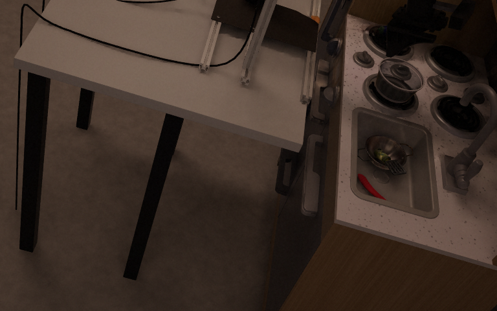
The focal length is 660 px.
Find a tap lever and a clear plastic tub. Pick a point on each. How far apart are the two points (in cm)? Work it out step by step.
Tap lever: pixel (474, 170), depth: about 128.0 cm
Clear plastic tub: pixel (407, 73), depth: about 150.3 cm
Offset in the image plane: about 22.8 cm
Depth offset = 150.3 - 128.0 = 22.3 cm
Total distance = sqrt(offset in the image plane^2 + depth offset^2) = sqrt(22.8^2 + 22.3^2) = 31.9 cm
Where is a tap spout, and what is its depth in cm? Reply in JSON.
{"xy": [492, 118], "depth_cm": 126.1}
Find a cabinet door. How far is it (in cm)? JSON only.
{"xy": [292, 258], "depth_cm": 149.2}
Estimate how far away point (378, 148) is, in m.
1.467
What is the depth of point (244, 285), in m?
1.786
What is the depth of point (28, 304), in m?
1.581
